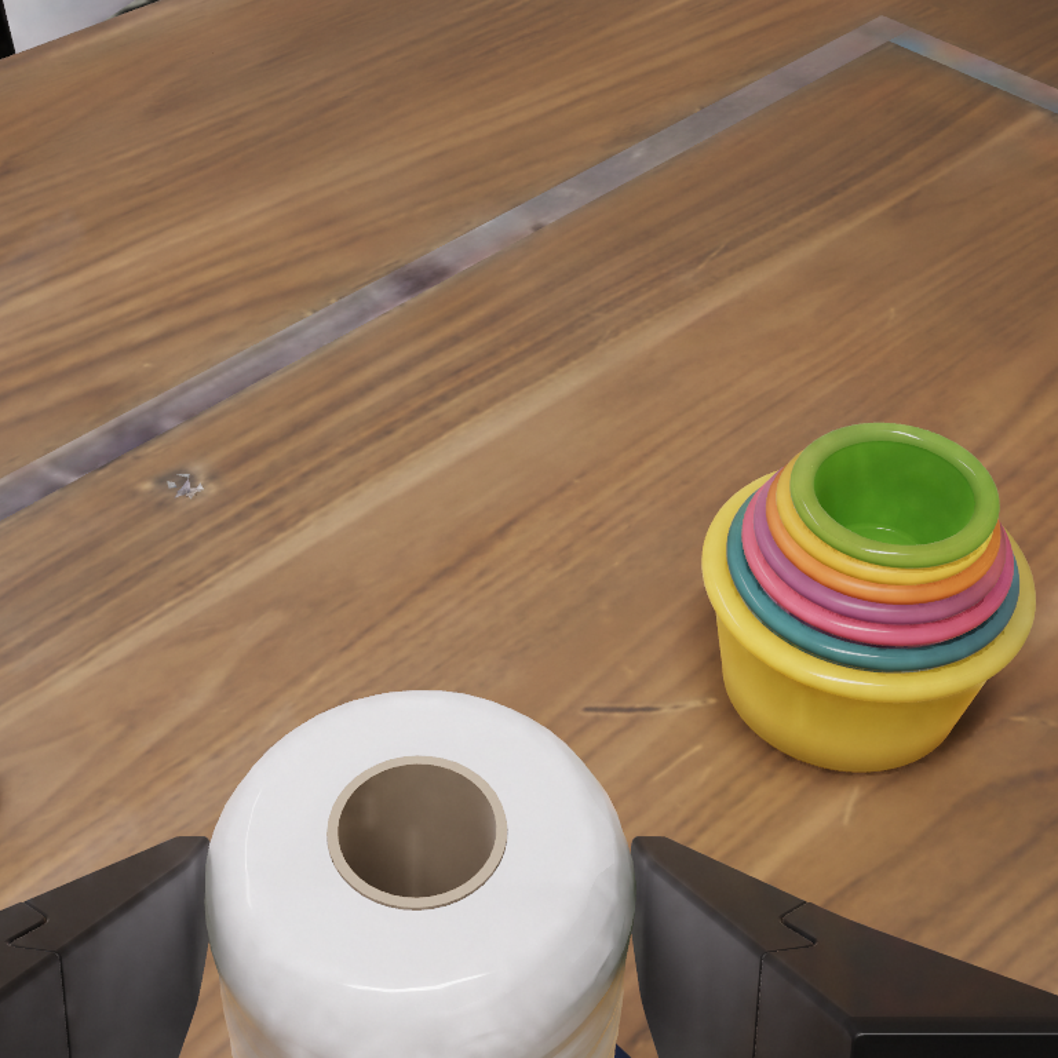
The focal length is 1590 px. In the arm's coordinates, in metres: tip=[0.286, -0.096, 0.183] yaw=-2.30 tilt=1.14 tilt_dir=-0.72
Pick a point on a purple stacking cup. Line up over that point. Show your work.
Purple stacking cup: at (853, 605)
Going straight down, the gripper lands: below the picture
Offset right in the picture ≈ 0.100 m
Offset up in the picture ≈ 0.160 m
Picture right, in the arm's axes = (cos(yaw), sin(yaw)) = (cos(-2.30), sin(-2.30)) = (-0.666, -0.746)
Picture up, in the arm's axes = (-sin(yaw), cos(yaw)) = (0.746, -0.666)
Move = offset right × picture right + offset up × picture up = 0.100 × (-0.666, -0.746) + 0.160 × (0.746, -0.666) = (0.053, -0.181) m
New position = tip + move = (0.286, -0.096) + (0.053, -0.181) = (0.339, -0.277) m
Distance to move = √(0.053² + (-0.181)²) = 0.189 m
Lined up to begin with (within 0.02 m)? 0.189 ≥ 0.02, so no
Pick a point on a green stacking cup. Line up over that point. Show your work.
Green stacking cup: at (903, 469)
Going straight down, the gripper lands: below the picture
Offset right in the picture ≈ 0.121 m
Offset up in the picture ≈ 0.206 m
Picture right, in the arm's axes = (cos(yaw), sin(yaw)) = (cos(-2.30), sin(-2.30)) = (-0.666, -0.746)
Picture up, in the arm's axes = (-sin(yaw), cos(yaw)) = (0.746, -0.666)
Move = offset right × picture right + offset up × picture up = 0.121 × (-0.666, -0.746) + 0.206 × (0.746, -0.666) = (0.073, -0.227) m
New position = tip + move = (0.286, -0.096) + (0.073, -0.227) = (0.359, -0.323) m
Distance to move = √(0.073² + (-0.227)²) = 0.238 m
Lined up to begin with (within 0.02 m)? 0.238 ≥ 0.02, so no
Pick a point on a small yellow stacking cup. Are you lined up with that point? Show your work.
Small yellow stacking cup: at (788, 511)
Going straight down, the gripper lands: below the picture
Offset right in the picture ≈ 0.087 m
Offset up in the picture ≈ 0.185 m
Picture right, in the arm's axes = (cos(yaw), sin(yaw)) = (cos(-2.30), sin(-2.30)) = (-0.666, -0.746)
Picture up, in the arm's axes = (-sin(yaw), cos(yaw)) = (0.746, -0.666)
Move = offset right × picture right + offset up × picture up = 0.087 × (-0.666, -0.746) + 0.185 × (0.746, -0.666) = (0.080, -0.188) m
New position = tip + move = (0.286, -0.096) + (0.080, -0.188) = (0.366, -0.284) m
Distance to move = √(0.080² + (-0.188)²) = 0.204 m
Lined up (within 0.02 m)? 0.204 ≥ 0.02, so no
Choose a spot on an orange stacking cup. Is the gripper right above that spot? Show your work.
Orange stacking cup: at (971, 577)
Going straight down, the gripper lands: below the picture
Offset right in the picture ≈ 0.130 m
Offset up in the picture ≈ 0.166 m
Picture right, in the arm's axes = (cos(yaw), sin(yaw)) = (cos(-2.30), sin(-2.30)) = (-0.666, -0.746)
Picture up, in the arm's axes = (-sin(yaw), cos(yaw)) = (0.746, -0.666)
Move = offset right × picture right + offset up × picture up = 0.130 × (-0.666, -0.746) + 0.166 × (0.746, -0.666) = (0.037, -0.208) m
New position = tip + move = (0.286, -0.096) + (0.037, -0.208) = (0.323, -0.304) m
Distance to move = √(0.037² + (-0.208)²) = 0.211 m
Lined up (within 0.02 m)? 0.211 ≥ 0.02, so no
